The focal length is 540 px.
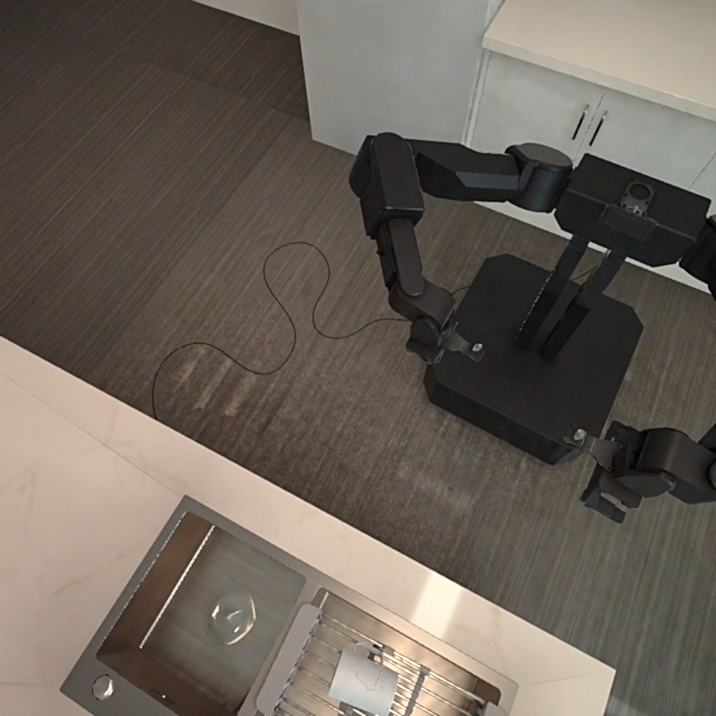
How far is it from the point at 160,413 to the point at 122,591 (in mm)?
1067

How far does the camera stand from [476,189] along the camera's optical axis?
1.069 meters

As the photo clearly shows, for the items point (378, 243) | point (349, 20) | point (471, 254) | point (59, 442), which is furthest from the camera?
point (471, 254)

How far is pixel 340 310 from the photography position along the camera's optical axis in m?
2.226

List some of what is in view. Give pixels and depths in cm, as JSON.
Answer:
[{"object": "white cup", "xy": [355, 673], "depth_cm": 97.3}, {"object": "metal dish rack", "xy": [275, 688], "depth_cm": 97.8}]

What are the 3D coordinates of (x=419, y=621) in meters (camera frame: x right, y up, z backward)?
(0.117, -0.504, -1.026)

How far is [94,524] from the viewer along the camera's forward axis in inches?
43.86

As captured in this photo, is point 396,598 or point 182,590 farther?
point 182,590

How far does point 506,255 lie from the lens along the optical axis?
2027mm

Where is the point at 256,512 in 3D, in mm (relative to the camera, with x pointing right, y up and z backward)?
(-211, -322, -1118)

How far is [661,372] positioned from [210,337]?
70.51 inches

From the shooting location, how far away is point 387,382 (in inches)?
82.17

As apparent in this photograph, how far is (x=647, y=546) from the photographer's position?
1.816m

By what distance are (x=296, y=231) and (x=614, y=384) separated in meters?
1.444

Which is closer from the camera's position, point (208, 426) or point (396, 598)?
point (396, 598)

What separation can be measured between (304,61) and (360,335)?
3.740ft

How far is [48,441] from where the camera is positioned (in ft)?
3.909

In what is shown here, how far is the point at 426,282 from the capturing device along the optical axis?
936 mm
